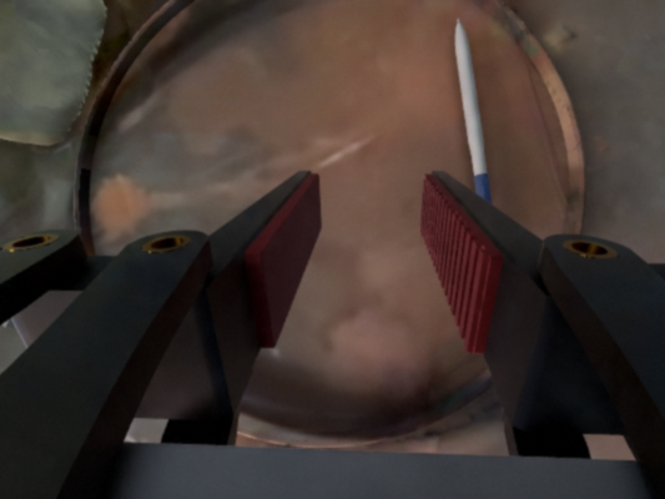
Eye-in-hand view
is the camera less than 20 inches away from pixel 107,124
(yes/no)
Yes.
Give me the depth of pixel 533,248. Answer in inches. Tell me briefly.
Roughly 2.1 inches.
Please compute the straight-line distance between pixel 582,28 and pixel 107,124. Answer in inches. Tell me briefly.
Best guess: 11.8 inches.
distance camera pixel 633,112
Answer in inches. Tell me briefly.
Maybe 7.1 inches.
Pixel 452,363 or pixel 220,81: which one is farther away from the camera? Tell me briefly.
Probably pixel 220,81.
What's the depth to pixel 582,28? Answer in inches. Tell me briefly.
Roughly 7.4 inches from the viewpoint.
